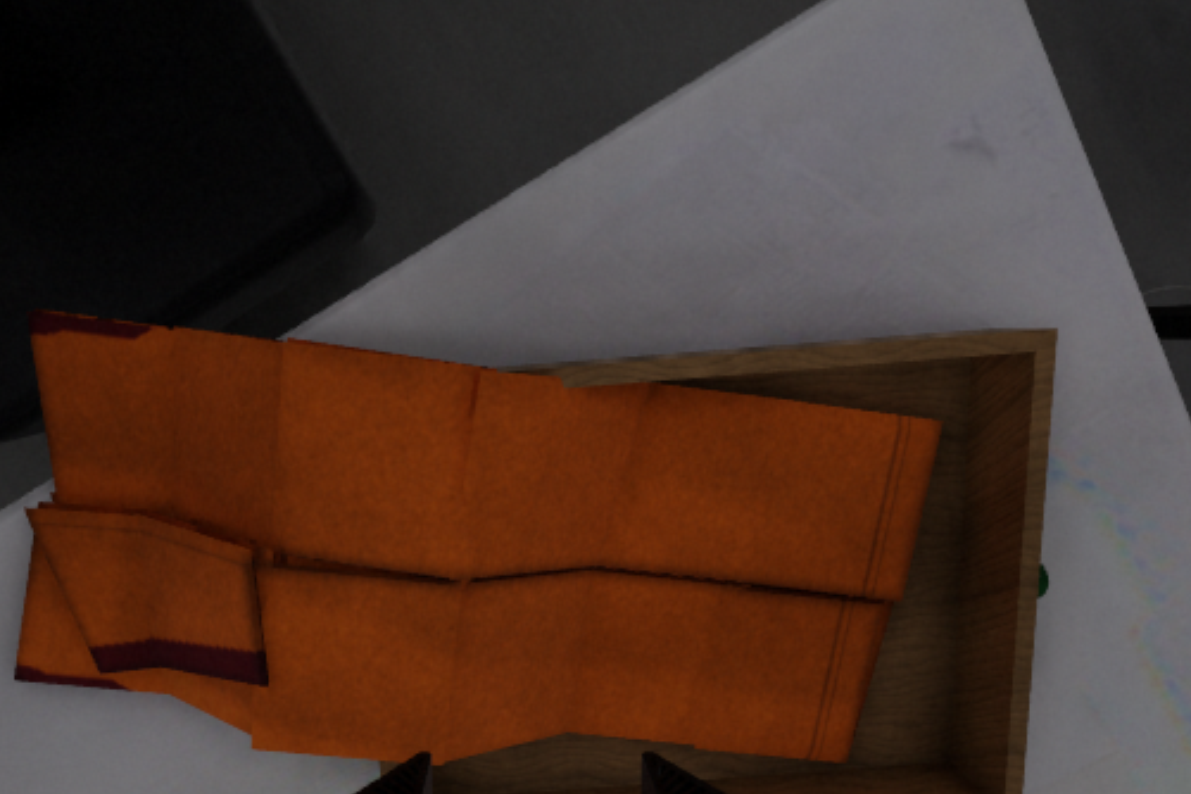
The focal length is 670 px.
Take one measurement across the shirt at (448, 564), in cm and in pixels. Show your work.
Physical size ≈ 37.9 cm
Opposite edges: (26, 513), (889, 619)
Apparent size = √((889 - 26)² + (619 - 513)²) = 869 px
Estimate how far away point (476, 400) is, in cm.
23.8
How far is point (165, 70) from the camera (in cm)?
70.4
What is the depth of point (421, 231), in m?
0.999
